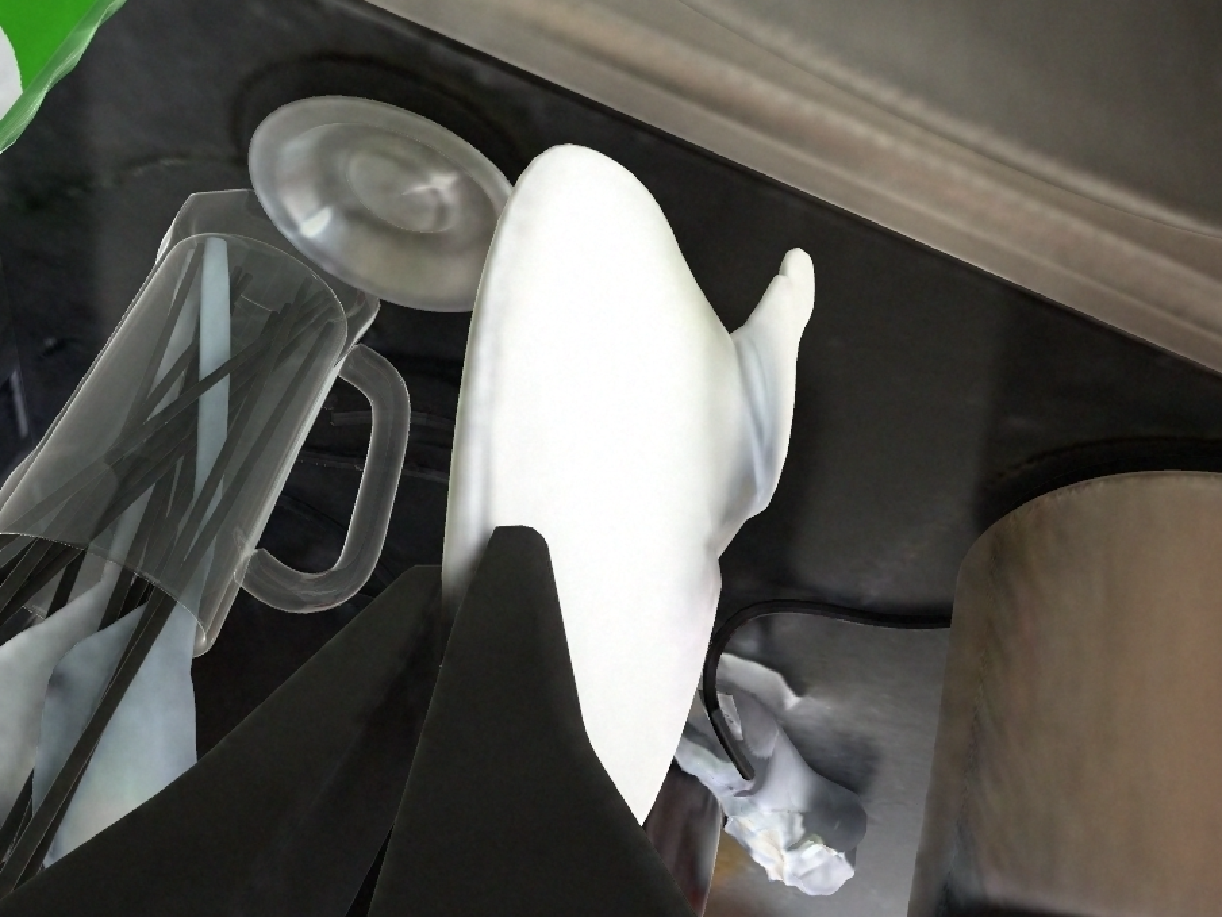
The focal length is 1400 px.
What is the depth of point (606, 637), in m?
0.14
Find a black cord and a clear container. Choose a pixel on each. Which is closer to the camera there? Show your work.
Black cord: at (733, 624), depth ≈ 56.6 cm
Clear container: at (175, 506), depth ≈ 38.4 cm
Compare the depths: 38.4 < 56.6
Answer: clear container
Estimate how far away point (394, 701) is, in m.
0.08
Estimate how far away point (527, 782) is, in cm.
6.2
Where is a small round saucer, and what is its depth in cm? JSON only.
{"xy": [421, 230], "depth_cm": 42.6}
